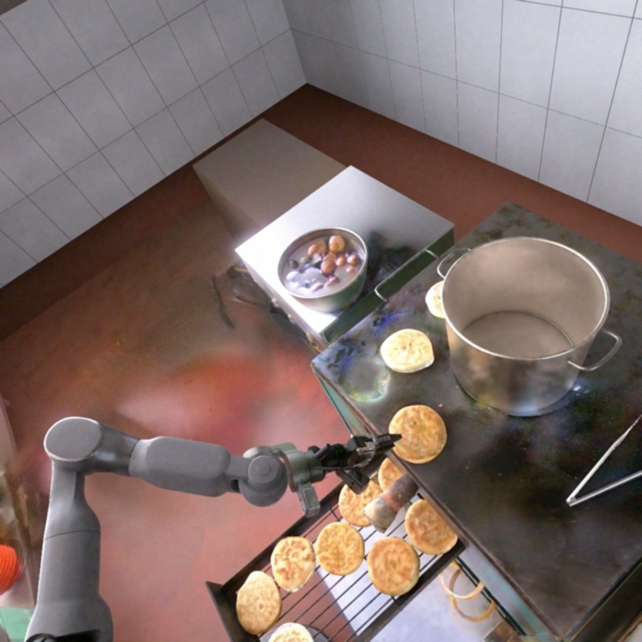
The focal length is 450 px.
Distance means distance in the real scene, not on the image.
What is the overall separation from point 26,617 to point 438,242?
6.339 feet

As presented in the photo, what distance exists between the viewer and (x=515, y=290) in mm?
1052

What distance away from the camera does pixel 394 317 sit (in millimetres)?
1199

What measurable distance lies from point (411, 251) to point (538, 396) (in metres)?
0.733

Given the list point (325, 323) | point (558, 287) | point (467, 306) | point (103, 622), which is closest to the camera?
point (103, 622)

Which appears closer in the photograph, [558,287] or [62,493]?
[62,493]

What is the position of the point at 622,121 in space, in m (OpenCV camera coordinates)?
(1.309, -0.867, 1.950)

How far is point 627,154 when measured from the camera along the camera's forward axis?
202.5 centimetres

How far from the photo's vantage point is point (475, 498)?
0.899 metres

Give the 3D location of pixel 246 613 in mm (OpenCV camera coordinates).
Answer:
(-179, 699, 1073)

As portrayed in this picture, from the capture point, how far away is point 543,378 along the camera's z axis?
83.5 cm

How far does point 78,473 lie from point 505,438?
84.8 centimetres

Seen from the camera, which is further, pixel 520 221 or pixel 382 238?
pixel 382 238

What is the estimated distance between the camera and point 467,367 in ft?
3.018

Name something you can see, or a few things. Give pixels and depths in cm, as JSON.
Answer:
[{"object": "big steel pot", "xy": [488, 295], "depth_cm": 106.9}, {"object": "golden pie", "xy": [419, 434], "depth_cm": 94.4}]

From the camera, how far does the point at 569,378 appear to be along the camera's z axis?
0.883m

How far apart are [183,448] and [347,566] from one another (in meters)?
0.525

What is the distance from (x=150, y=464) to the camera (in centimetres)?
80.9
